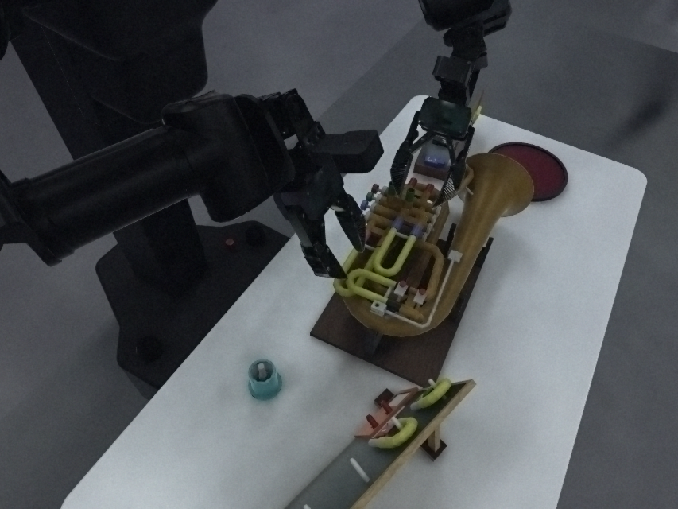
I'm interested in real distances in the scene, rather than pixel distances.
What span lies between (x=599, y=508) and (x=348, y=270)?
1.19 metres

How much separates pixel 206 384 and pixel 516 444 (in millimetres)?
499

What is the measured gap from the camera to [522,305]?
90.3 cm

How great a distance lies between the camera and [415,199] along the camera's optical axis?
883mm

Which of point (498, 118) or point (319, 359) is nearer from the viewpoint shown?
point (319, 359)

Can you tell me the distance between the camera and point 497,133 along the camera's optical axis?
121.6cm

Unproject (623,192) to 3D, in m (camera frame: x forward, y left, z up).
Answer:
(1.092, -0.648, 0.140)

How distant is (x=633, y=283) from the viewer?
6.248ft

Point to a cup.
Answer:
[273, 388]

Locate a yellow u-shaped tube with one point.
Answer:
(384, 442)

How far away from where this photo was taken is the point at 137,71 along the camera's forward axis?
0.77 m

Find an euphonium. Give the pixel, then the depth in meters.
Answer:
(498, 177), 0.917 meters

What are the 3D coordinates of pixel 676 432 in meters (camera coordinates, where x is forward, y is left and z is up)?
(1.550, -1.092, -0.575)

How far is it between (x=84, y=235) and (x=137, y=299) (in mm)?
1071

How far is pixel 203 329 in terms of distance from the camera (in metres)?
1.40

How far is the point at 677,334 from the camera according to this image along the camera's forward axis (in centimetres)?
176.9

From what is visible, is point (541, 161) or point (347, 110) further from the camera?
point (347, 110)

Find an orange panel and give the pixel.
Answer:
(395, 402)

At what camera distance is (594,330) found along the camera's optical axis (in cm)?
87.1

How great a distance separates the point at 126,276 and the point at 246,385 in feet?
2.87

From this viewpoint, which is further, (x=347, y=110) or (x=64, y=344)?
(x=347, y=110)
